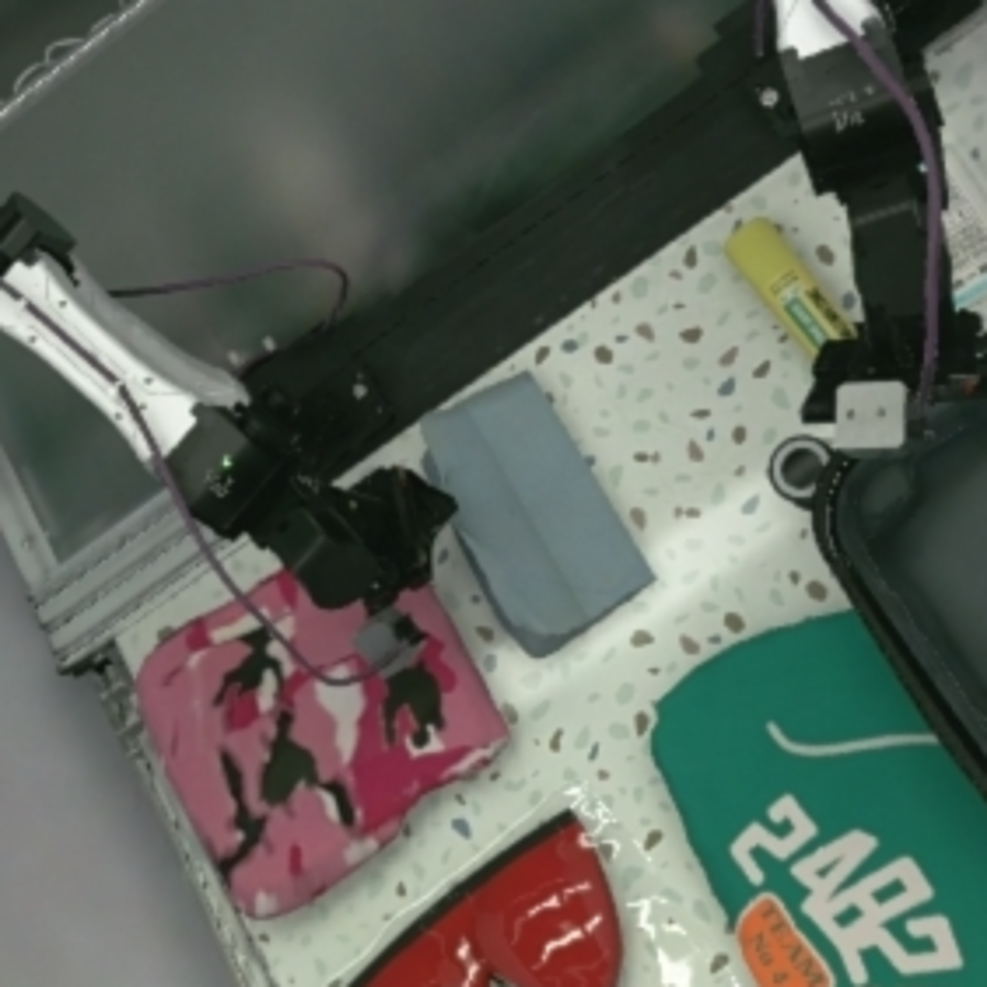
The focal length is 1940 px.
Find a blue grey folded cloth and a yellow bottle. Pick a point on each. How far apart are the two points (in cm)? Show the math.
Blue grey folded cloth: pixel (544, 530), depth: about 162.9 cm
Yellow bottle: pixel (817, 309), depth: about 157.3 cm
Difference in the image plane: about 28.3 cm
Depth difference = 162.9 - 157.3 = 5.6 cm
Distance = sqrt(difference in the image plane^2 + depth difference^2) = sqrt(28.3^2 + 5.6^2) = 28.8 cm
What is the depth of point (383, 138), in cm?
180.3
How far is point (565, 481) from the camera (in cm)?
164.0
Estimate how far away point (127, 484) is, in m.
1.821
